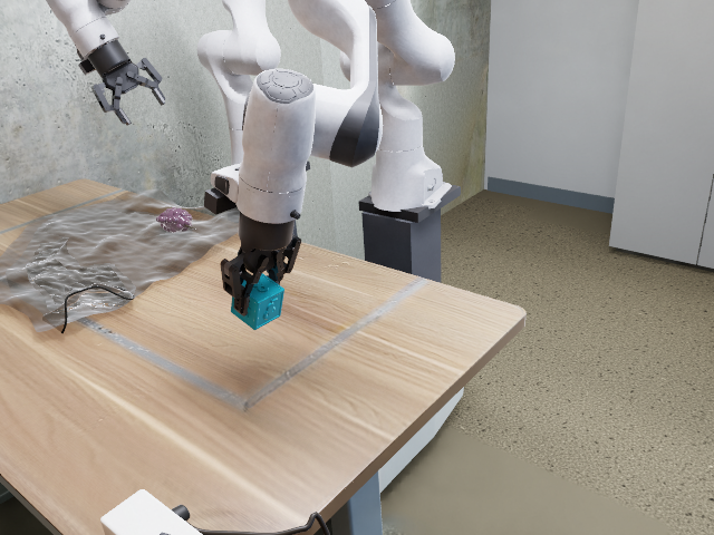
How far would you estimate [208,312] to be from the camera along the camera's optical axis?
1.16 metres

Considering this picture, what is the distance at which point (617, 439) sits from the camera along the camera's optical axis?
78.65 inches

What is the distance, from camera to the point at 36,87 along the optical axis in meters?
1.79

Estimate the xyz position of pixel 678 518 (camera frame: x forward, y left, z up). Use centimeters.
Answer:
(171.6, -86.9, -67.9)

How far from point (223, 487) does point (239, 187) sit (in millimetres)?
374

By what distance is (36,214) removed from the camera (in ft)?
5.54

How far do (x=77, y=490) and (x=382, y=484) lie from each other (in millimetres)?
1130

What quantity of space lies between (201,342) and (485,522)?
3.549ft

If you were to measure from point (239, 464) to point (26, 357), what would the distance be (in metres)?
0.49

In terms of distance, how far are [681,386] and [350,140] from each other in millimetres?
1874

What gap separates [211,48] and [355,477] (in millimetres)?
1273

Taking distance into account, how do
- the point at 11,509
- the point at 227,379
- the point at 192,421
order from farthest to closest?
the point at 11,509 → the point at 227,379 → the point at 192,421

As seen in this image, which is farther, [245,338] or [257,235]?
[245,338]

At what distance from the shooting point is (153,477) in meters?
0.80

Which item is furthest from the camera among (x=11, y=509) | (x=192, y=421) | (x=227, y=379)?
(x=11, y=509)

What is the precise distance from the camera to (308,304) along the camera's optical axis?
3.807 feet

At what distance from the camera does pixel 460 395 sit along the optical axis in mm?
2124

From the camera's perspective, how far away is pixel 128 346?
3.526ft

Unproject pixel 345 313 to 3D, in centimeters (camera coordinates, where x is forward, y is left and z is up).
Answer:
(112.3, 2.1, -8.2)

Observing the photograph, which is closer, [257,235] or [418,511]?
[257,235]

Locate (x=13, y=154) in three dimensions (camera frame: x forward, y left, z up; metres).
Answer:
(1.787, 0.965, 0.318)

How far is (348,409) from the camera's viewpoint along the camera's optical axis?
2.915 feet

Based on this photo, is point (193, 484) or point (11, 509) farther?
point (11, 509)
